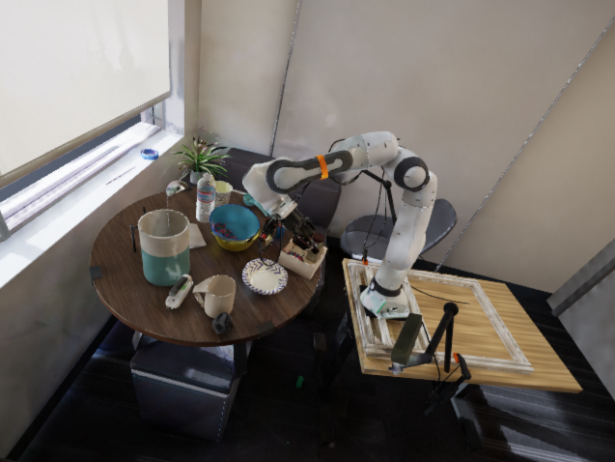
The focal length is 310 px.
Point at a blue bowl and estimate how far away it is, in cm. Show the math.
Location: (244, 227)
Endpoints: (209, 223), (259, 223)
Apparent span = 259 - 209 = 50 px
Real span ≈ 17.5 cm
Distance from the camera = focal length * real span / apparent span = 310 * 17.5 / 50 = 108.5 cm
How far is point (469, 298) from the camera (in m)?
1.611
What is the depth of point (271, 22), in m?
1.908
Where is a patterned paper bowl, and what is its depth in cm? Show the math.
Location: (251, 276)
Endpoints: (243, 271), (286, 283)
Apparent span = sqrt((286 - 243)^2 + (283 - 271)^2) = 45 px
Real span ≈ 14.5 cm
Distance from the camera = focal length * real span / apparent span = 310 * 14.5 / 45 = 99.9 cm
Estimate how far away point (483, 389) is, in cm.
209.2
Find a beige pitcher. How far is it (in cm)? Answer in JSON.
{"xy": [214, 288], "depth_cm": 89.3}
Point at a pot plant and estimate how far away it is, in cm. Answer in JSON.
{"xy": [196, 169], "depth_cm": 213.5}
